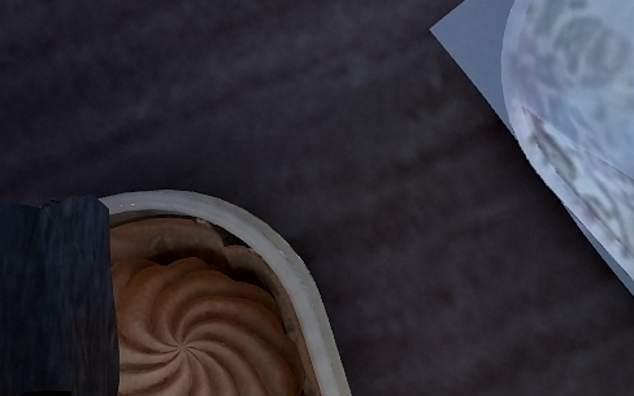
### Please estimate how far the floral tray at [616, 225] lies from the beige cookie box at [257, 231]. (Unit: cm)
7.2 centimetres.

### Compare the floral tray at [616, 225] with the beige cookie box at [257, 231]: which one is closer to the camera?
The beige cookie box.

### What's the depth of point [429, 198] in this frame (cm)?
18.9 centimetres.

